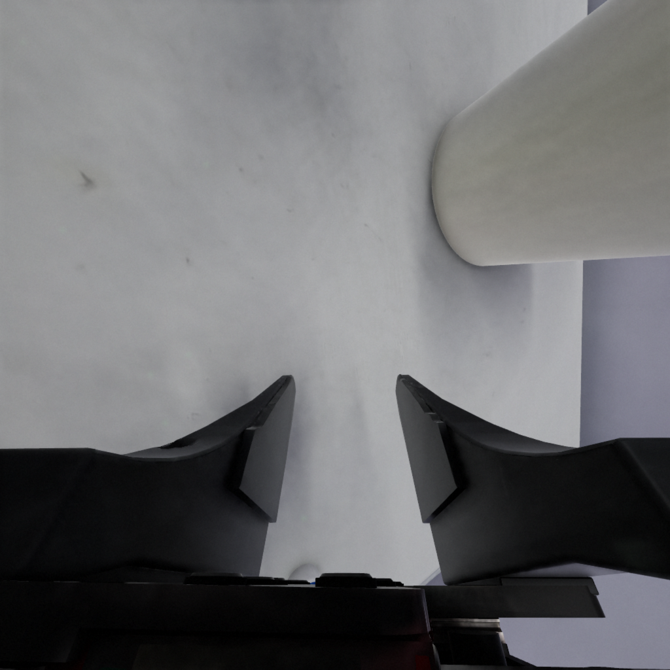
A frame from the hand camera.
(1) you're the gripper. is the surface at (448, 145) less than 6.4 inches from your fingertips? Reply YES or NO.
Solution: NO
(2) How far is the surface at (544, 357) from the end of the gripper fingers? Round it. Tell me briefly.
Solution: 16 inches away.
(3) In this wrist-cam shot, is the surface at (525, 105) on the left or the right side of the fingers? Answer in a sentence.
Solution: That's right.
(4) What's the remaining forward stroke to the surface at (525, 105)? Round it. Answer in a sentence.
Solution: That'd be 7 inches.
